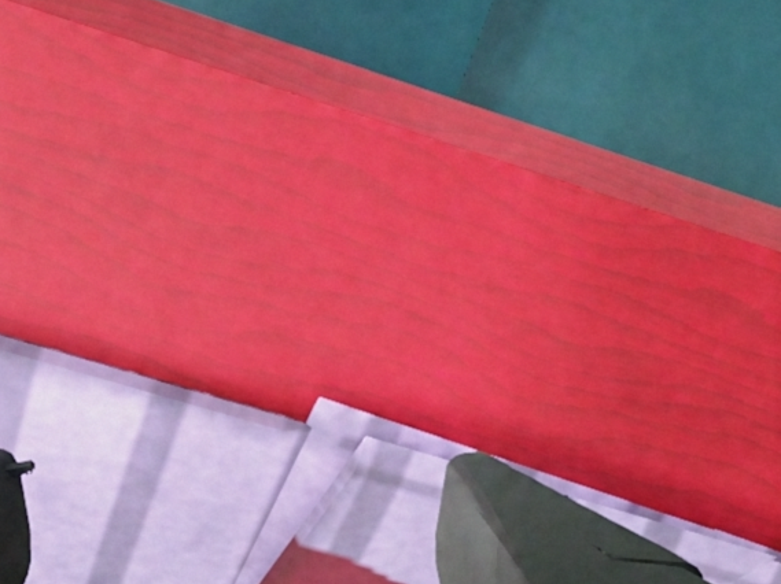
From the hand's current position, pixel (608, 215) is to the right.
The off-center distance of pixel (313, 221) from the gripper centerline is 0.6 cm right.
The axial distance from the jaws to pixel (313, 221) is 6.5 cm.
The gripper, to aim squarely at pixel (313, 221), must move in the image up.
From the viewpoint of this photo, pixel (608, 215) is 15.1 cm away.
